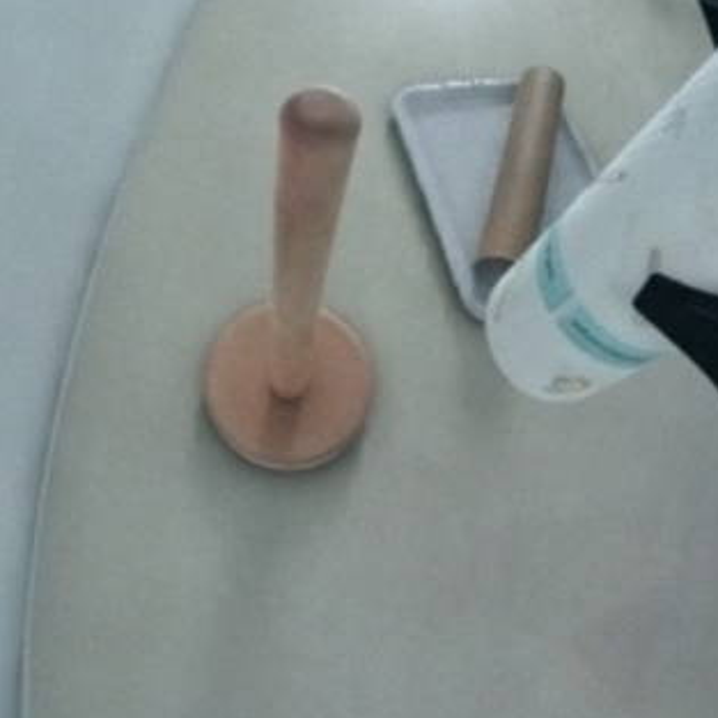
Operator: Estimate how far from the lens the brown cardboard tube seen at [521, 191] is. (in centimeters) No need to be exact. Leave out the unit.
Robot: 49
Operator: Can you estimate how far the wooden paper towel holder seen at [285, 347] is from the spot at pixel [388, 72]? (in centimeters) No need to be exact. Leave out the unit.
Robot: 39
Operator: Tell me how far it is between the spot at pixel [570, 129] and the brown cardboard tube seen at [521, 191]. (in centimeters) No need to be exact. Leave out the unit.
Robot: 15
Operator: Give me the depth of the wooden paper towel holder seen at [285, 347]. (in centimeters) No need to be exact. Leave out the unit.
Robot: 33
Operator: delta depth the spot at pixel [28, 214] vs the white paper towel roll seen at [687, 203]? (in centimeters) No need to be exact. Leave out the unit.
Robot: 18
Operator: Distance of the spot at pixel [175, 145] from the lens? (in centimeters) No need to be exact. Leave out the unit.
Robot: 52
